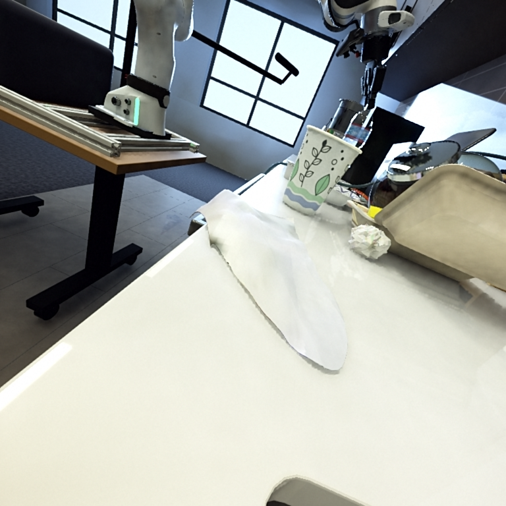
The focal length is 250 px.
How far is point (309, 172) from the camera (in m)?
0.356
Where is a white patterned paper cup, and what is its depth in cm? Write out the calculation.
Location: (309, 172)
Edge pixels: (298, 210), (335, 136)
Size in the image = sqrt((335 - 298)^2 + (210 - 136)^2) = 83 px
Physical size: about 11.2 cm
Depth = focal length * physical size / size in the image = 250 * 11.2 / 83 = 33.7 cm
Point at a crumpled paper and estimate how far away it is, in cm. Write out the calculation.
Location: (372, 245)
Edge pixels: (351, 232), (386, 250)
Size in the image = sqrt((386 - 351)^2 + (250 - 232)^2) = 39 px
Physical size: about 4.8 cm
Depth = focal length * physical size / size in the image = 250 * 4.8 / 39 = 30.8 cm
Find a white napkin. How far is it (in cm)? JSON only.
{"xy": [275, 257], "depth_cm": 19.8}
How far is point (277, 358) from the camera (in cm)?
11.6
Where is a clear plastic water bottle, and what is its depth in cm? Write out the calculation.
Location: (365, 118)
Edge pixels: (351, 121), (371, 131)
Size in the image = sqrt((371 - 351)^2 + (131 - 121)^2) = 22 px
Physical size: about 7.0 cm
Depth = focal length * physical size / size in the image = 250 * 7.0 / 22 = 79.5 cm
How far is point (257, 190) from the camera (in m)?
0.409
